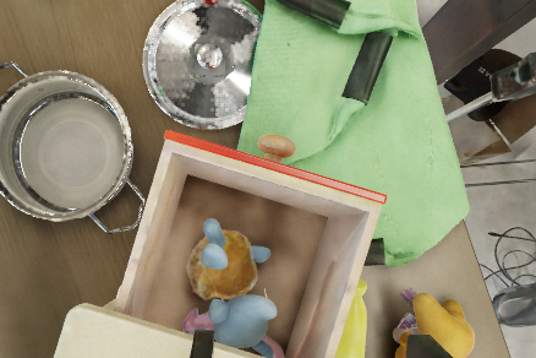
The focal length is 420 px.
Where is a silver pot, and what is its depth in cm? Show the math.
Pixel: (77, 124)
Endpoints: (45, 220), (77, 73)
Size in pixels = √((77 - 45)² + (220 - 73)²) = 150 px
Actual size ≈ 9.9 cm
Distance = focal length · actual size / size in pixels = 420 · 9.9 / 150 = 27.7 cm
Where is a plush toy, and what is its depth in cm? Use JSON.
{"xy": [236, 270], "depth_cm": 25.9}
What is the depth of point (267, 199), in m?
0.291
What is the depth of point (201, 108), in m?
0.304
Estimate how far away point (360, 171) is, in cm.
30.1
